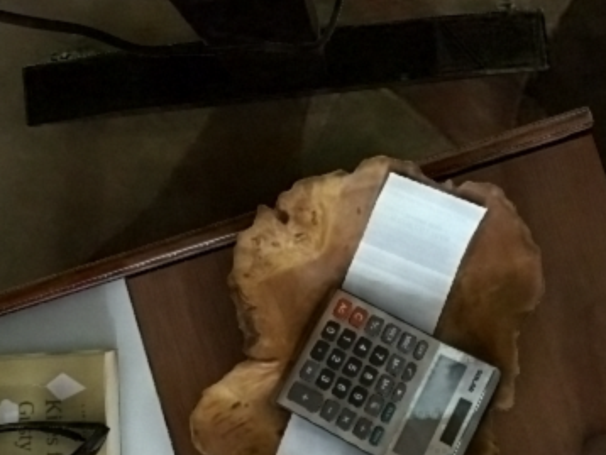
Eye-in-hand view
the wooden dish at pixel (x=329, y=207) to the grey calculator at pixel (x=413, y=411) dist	17 centimeters
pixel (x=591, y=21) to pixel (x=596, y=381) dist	57 centimeters
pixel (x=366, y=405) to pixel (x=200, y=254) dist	19 centimeters
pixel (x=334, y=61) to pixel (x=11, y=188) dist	46 centimeters
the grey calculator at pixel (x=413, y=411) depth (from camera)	69 centimeters
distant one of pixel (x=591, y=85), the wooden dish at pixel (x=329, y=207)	pixel (x=591, y=85)
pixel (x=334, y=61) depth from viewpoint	103 centimeters
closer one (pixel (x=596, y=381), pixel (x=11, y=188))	pixel (x=596, y=381)
